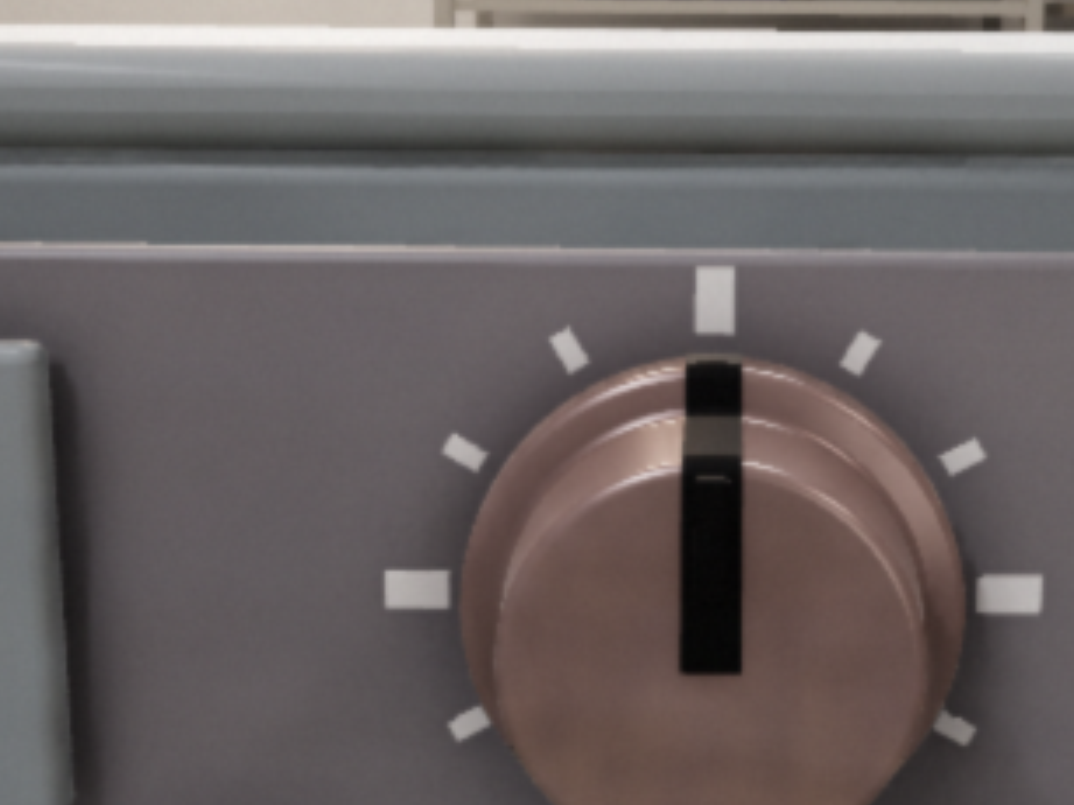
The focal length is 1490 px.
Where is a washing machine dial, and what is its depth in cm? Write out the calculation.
Pixel: (739, 673)
Opposite edges: (535, 783), (891, 427)
Size in pixels = sqrt((891 - 535)^2 + (783 - 427)^2) = 503 px
Actual size: about 4.6 cm
Depth = focal length * actual size / size in pixels = 1490 * 4.6 / 503 = 13.6 cm
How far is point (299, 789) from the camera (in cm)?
15.4
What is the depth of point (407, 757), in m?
0.154
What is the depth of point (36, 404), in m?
0.144
